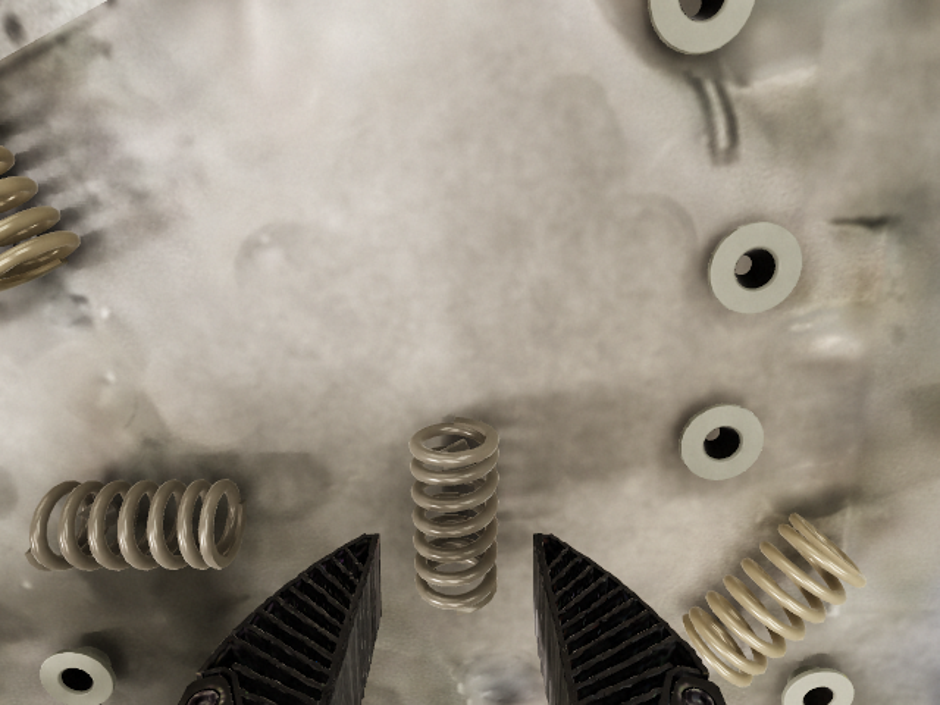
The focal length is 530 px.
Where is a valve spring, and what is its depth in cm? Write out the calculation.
Position in the image: (445, 533)
Edges: (453, 423), (453, 609)
Apparent span = 609 - 423 = 186 px
True span ≈ 5.4 cm
Depth = focal length · true span / apparent span = 530 · 5.4 / 186 = 15.4 cm
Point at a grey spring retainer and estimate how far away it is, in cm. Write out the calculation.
Position in the image: (732, 445)
Edges: (678, 442), (763, 442)
Apparent span = 763 - 678 = 85 px
True span ≈ 2.6 cm
Depth = focal length · true span / apparent span = 530 · 2.6 / 85 = 16.2 cm
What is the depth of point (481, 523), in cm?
15.1
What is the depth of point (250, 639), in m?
0.106
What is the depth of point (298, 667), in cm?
10.0
